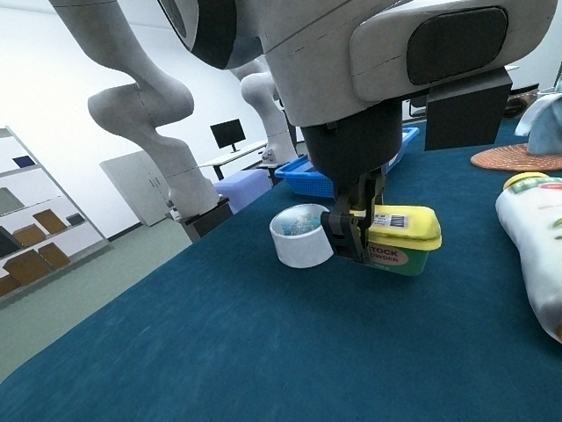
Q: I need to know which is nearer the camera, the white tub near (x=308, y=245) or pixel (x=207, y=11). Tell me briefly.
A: Should be pixel (x=207, y=11).
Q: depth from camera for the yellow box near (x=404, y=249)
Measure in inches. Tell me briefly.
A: Depth: 7.2 inches.
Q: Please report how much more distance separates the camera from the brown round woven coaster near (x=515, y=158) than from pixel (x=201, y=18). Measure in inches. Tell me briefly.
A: I'd say 10.1 inches.
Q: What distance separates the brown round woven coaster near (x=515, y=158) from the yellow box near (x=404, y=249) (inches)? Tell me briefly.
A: approx 16.8 inches
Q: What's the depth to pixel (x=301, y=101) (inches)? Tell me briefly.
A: It's about 4.5 inches away.
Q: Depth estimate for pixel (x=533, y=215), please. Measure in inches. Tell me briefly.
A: Around 7.1 inches.
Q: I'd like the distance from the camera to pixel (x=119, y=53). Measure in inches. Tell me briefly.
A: I'd estimate 15.4 inches.
